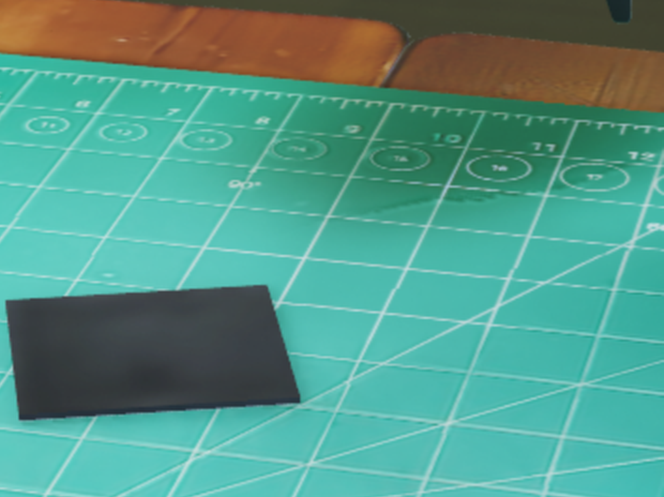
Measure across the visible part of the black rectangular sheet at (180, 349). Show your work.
Real size: about 6.3 cm
Endpoints: (11, 360), (284, 343)
Size in the image = sqrt((284 - 11)^2 + (360 - 343)^2) = 274 px
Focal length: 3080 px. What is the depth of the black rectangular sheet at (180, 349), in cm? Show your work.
Depth = focal length * real size / size in the image = 3080 * 6.3 / 274 = 70.8 cm
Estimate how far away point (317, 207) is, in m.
0.781
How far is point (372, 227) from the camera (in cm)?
77.0
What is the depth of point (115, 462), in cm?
66.4
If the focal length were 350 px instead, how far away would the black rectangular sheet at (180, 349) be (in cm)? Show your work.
Depth = focal length * real size / size in the image = 350 * 6.3 / 274 = 8.0 cm
